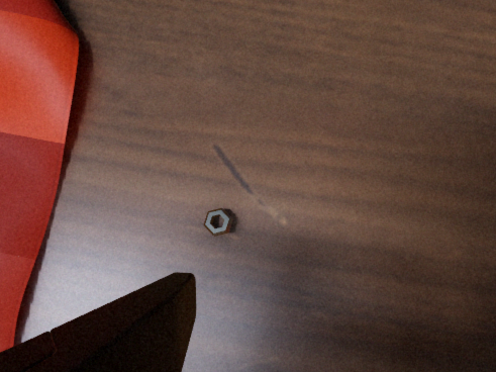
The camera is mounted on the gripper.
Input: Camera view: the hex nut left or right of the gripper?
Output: left
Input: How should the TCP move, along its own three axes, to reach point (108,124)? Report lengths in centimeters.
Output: 8.3 left, 2.3 up and 8.7 forward
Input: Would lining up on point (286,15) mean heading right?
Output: Nope.
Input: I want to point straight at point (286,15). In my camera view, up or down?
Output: up
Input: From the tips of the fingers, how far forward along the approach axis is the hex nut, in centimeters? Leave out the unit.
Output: 6.7
